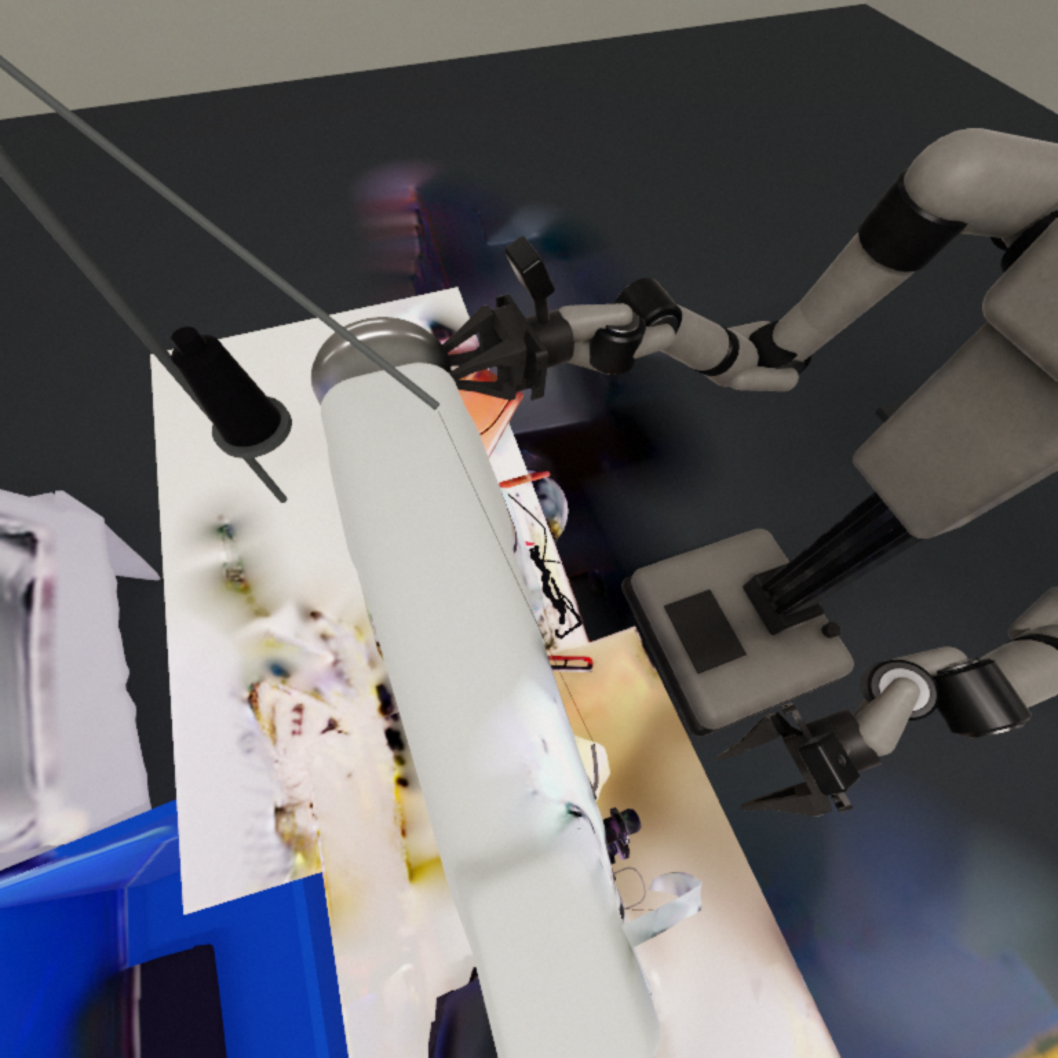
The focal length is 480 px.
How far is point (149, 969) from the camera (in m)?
1.051
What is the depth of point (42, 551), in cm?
117.1
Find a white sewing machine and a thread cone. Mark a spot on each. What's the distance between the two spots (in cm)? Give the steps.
White sewing machine: at (447, 620), depth ≈ 32.4 cm
Thread cone: at (251, 416), depth ≈ 54.6 cm
Offset in the image plane ≈ 31.9 cm
Depth offset = 54.6 − 32.4 = 22.2 cm
Distance = √(offset in the image plane² + depth offset²) = √(31.9² + 22.2²) = 38.9 cm
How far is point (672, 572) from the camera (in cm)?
142.2
